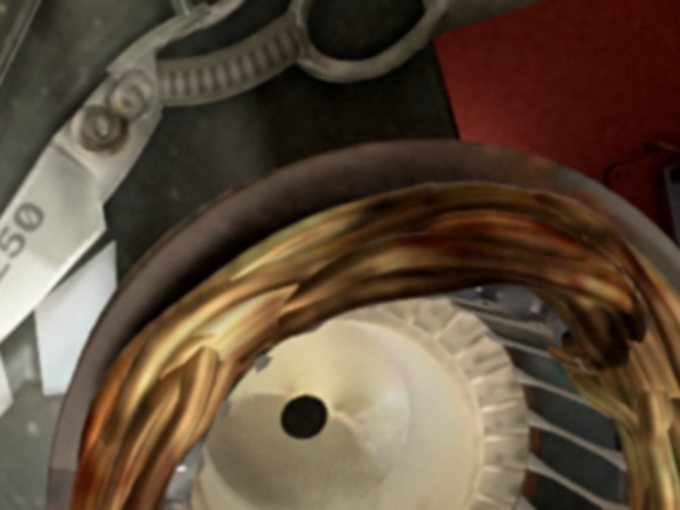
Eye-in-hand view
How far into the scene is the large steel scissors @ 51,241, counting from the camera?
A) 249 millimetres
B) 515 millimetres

A)

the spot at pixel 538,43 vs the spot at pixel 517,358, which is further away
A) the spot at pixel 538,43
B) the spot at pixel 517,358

A)

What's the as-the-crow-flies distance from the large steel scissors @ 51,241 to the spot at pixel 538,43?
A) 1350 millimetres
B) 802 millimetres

B)

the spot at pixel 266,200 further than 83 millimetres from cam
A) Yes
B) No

A)

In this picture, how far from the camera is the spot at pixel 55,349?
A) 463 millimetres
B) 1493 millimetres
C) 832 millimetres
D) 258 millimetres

D)

